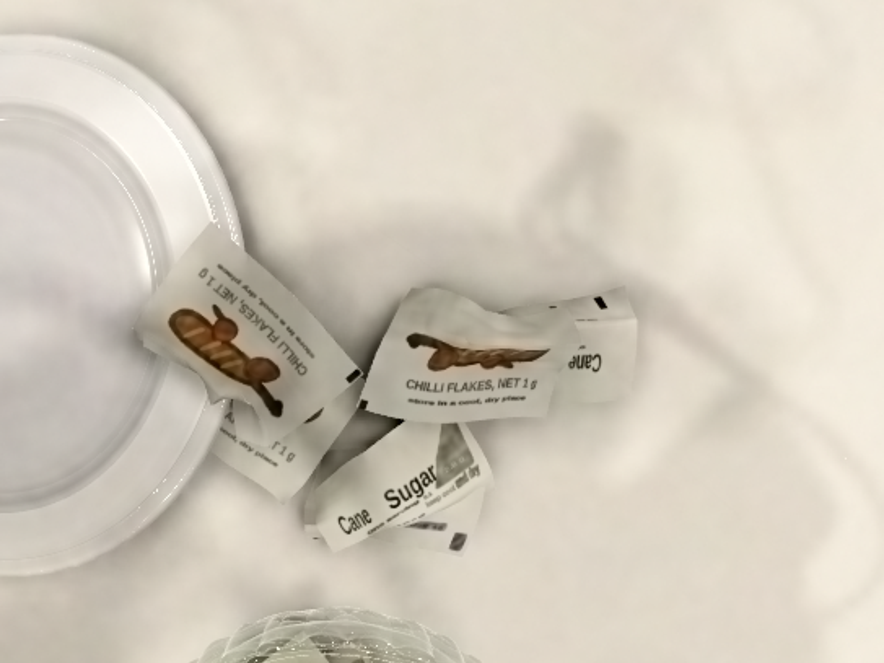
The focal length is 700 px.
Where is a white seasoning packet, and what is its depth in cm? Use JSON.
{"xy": [243, 331], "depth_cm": 20.5}
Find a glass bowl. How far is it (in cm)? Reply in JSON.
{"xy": [287, 623], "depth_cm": 19.0}
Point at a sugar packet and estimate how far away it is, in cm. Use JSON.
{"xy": [609, 360], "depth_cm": 21.2}
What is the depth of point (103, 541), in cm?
21.8
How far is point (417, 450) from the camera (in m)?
0.211
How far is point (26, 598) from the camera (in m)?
0.235
